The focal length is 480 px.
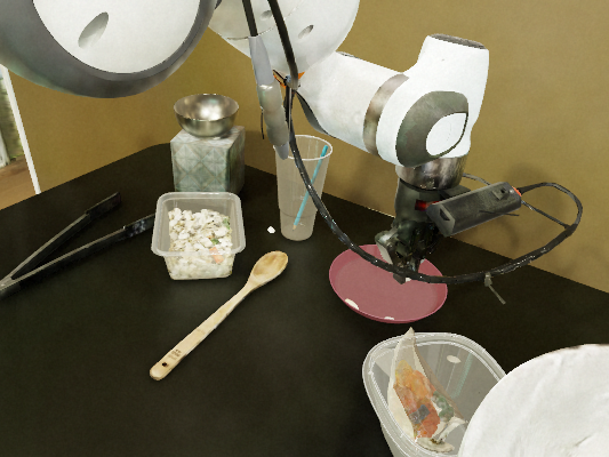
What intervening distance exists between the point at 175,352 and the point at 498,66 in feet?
2.088

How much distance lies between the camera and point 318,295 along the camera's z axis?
0.757m

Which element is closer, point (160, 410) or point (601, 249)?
point (160, 410)

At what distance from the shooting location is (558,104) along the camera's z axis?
0.730 m

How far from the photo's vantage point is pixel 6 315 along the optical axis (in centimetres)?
67.7

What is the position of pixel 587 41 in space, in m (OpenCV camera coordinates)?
(0.395, -0.260, 0.676)

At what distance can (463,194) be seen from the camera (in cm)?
60.7

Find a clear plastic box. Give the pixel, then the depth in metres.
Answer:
(176,262), 0.733 metres

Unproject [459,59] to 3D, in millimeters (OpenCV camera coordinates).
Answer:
(168, -183, 524)

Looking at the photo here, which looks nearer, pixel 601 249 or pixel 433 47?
pixel 433 47

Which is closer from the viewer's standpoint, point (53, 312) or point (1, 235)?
point (53, 312)

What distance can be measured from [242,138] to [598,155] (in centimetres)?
62.0

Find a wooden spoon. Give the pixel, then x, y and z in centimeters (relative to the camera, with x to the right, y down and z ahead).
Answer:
(262, 272), at (-6.8, 7.1, 78.0)

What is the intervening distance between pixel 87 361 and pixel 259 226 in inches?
15.28

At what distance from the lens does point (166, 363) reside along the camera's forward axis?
0.619 m

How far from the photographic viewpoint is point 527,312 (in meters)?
0.757

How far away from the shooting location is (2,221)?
34.13 inches

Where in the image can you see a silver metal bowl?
[211, 115]

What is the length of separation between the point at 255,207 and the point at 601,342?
627 millimetres

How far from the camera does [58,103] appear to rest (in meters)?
1.415
